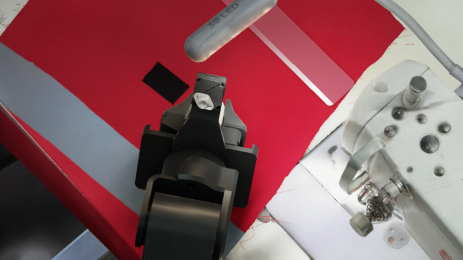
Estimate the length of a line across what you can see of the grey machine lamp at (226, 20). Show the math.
Actual size ~ 2.4 cm
Edge pixels: (220, 12), (237, 34)
Size in pixels = sqrt((237 - 220)**2 + (34 - 12)**2) = 28 px
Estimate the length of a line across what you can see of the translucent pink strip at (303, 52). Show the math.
Actual size ~ 3.5 cm
Edge pixels: (289, 67), (314, 42)
Size in pixels = sqrt((314 - 289)**2 + (67 - 42)**2) = 35 px
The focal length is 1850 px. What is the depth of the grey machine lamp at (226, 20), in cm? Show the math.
Depth = focal length * actual size / size in pixels = 1850 * 2.4 / 28 = 158.6 cm
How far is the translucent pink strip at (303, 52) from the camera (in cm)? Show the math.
Depth = focal length * actual size / size in pixels = 1850 * 3.5 / 35 = 185.0 cm
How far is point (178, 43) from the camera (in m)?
1.767
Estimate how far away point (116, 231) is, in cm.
170.8
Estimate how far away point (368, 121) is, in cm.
151.3
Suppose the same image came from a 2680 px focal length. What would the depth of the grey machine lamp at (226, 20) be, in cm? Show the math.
Depth = focal length * actual size / size in pixels = 2680 * 2.4 / 28 = 229.7 cm
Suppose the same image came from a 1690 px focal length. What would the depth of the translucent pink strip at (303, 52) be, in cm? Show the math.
Depth = focal length * actual size / size in pixels = 1690 * 3.5 / 35 = 169.0 cm
